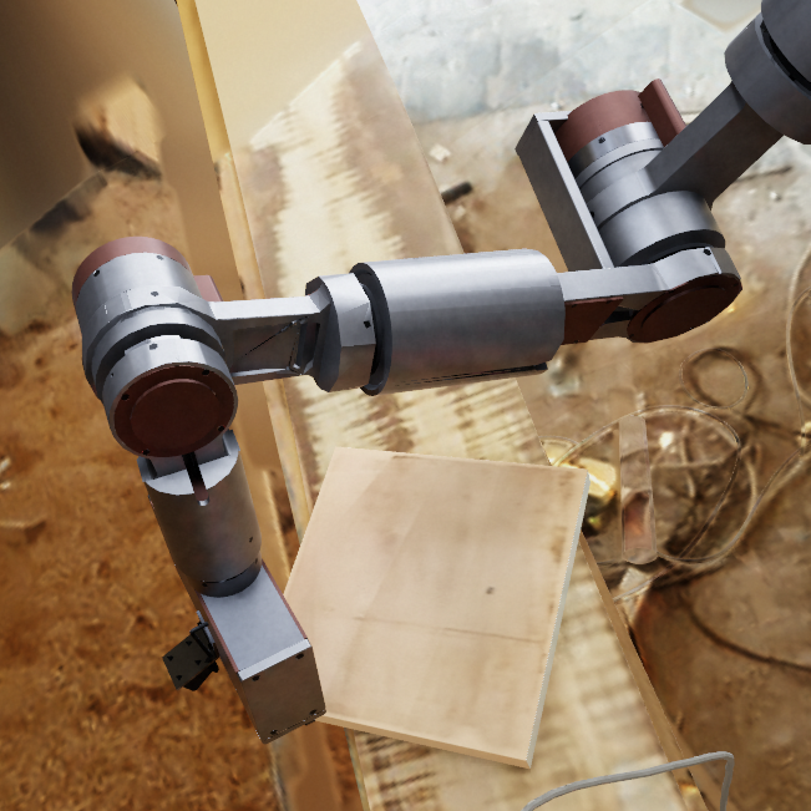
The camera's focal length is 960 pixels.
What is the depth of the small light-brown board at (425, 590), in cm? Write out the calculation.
Actual size ≈ 20.6 cm
Endpoints: (294, 563), (561, 619)
Apparent size = √((561 - 294)² + (619 - 563)²) = 273 px
Distance from the camera = focal length × actual size / apparent size = 960 × 20.6 / 273 = 72.4 cm
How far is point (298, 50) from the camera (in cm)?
114.9
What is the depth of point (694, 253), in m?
0.561
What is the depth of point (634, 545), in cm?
155.2
